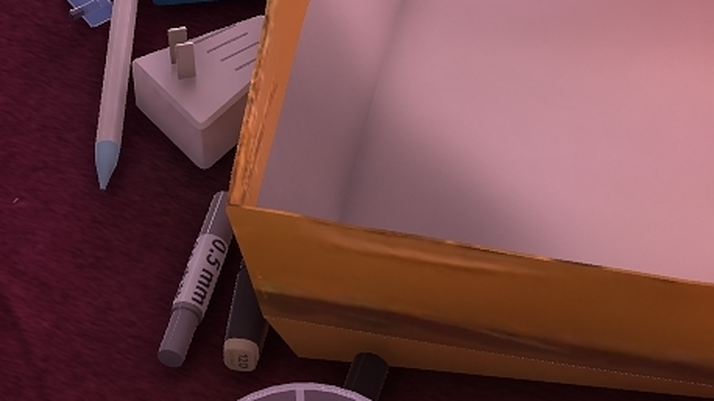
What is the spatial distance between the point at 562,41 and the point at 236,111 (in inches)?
4.87

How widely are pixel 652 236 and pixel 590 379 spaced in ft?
0.218

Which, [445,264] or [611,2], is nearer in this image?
[445,264]

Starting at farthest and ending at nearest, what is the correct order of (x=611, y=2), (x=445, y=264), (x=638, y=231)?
1. (x=611, y=2)
2. (x=638, y=231)
3. (x=445, y=264)

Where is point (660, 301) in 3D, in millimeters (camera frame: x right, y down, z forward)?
(93, 31, 923)

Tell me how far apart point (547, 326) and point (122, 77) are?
0.651 feet

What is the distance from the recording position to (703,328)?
0.929m

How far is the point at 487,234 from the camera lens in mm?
1005

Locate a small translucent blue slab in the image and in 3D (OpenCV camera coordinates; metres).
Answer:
[98, 3], at (-0.093, -0.071, 1.078)

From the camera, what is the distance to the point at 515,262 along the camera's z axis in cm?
92.2

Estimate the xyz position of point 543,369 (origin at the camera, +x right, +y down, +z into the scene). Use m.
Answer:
(0.060, 0.054, 0.960)

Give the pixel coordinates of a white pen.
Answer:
[109, 110]

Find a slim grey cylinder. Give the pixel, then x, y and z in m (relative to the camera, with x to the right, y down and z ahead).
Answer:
(203, 261), at (-0.051, 0.020, 0.991)

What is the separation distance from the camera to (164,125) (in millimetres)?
1039

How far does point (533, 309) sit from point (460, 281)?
0.98 inches

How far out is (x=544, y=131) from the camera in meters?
1.037

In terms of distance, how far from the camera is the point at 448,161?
3.374 ft

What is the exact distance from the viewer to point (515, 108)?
3.428 ft

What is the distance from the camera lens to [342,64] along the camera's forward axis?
3.389 ft
